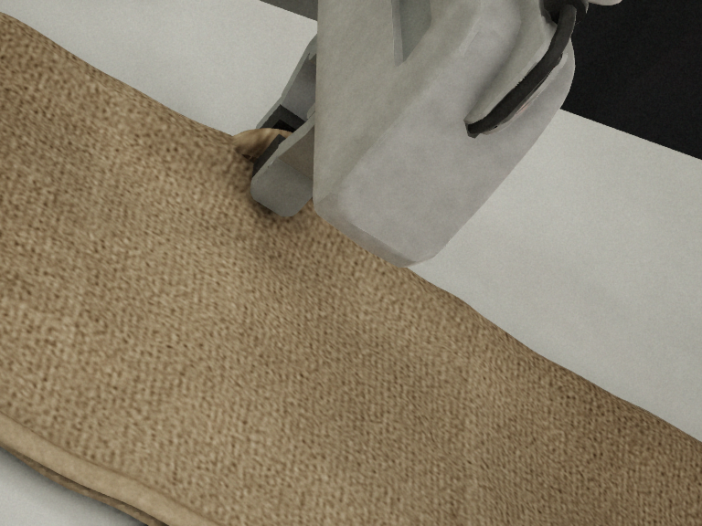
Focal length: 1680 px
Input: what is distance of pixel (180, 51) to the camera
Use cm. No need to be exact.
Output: 60 centimeters.
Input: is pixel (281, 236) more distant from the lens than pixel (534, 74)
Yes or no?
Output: Yes.
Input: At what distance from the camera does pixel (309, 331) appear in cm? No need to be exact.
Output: 52 centimeters.
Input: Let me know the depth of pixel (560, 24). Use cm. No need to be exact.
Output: 42 centimeters.
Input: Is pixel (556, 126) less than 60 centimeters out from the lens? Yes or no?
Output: No.
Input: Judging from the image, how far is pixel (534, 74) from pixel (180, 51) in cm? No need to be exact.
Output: 21 centimeters.
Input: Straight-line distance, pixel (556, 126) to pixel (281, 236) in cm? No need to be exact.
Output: 25 centimeters.
